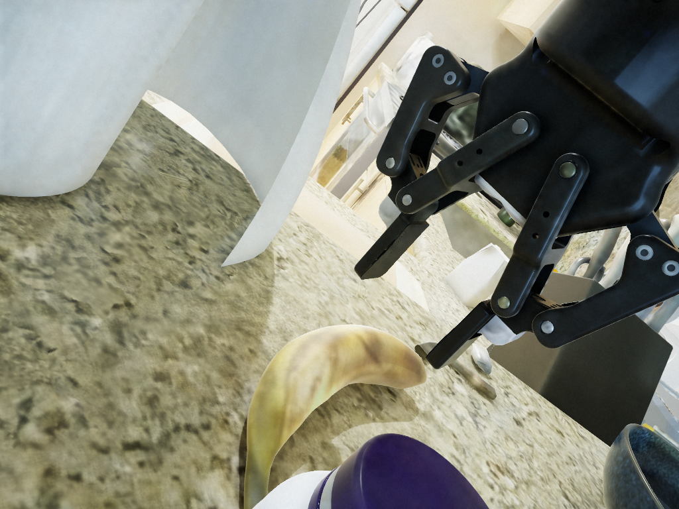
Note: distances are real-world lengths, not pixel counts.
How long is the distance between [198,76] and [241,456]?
309mm

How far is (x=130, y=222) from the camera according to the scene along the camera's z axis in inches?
11.64

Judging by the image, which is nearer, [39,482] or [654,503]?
[39,482]

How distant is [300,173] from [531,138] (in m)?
0.136

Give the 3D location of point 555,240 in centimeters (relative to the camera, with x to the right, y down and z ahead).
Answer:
(9.1, -0.6, 24.2)

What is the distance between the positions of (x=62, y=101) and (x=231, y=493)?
164mm

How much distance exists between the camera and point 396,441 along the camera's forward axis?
0.112 meters

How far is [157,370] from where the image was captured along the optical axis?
0.232 m

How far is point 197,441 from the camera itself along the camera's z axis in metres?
0.219

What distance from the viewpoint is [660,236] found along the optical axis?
206 mm

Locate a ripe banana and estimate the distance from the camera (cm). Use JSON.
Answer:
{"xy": [307, 373], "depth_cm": 24.9}

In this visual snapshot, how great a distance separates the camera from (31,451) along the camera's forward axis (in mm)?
174

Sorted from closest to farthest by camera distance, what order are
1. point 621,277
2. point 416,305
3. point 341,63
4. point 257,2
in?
point 621,277 → point 341,63 → point 257,2 → point 416,305

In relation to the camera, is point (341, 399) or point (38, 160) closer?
point (38, 160)

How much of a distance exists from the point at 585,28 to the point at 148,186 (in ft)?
0.793

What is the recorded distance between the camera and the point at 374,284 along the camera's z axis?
17.81 inches

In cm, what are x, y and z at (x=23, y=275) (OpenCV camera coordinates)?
(-12.2, 0.8, 22.2)

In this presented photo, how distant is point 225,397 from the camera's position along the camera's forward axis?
24.7 centimetres
